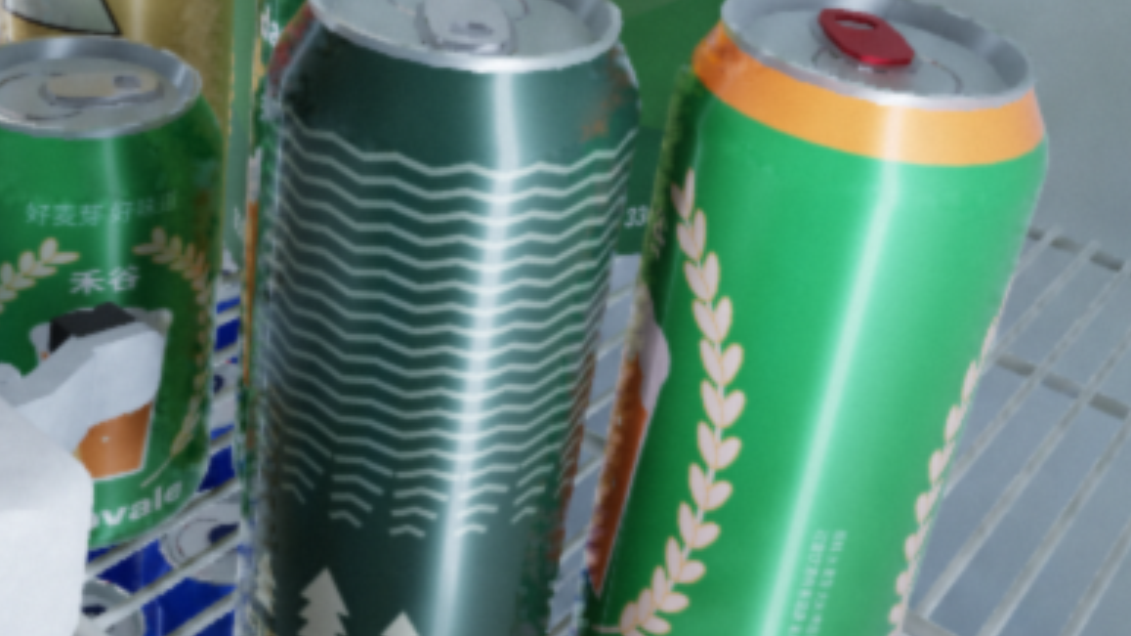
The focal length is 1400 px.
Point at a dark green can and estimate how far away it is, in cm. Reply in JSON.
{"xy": [511, 121], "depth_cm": 21.7}
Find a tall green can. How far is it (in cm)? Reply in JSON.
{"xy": [836, 162], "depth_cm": 22.2}
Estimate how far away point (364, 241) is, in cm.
22.5
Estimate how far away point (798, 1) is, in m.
0.267
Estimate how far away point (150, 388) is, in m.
0.286
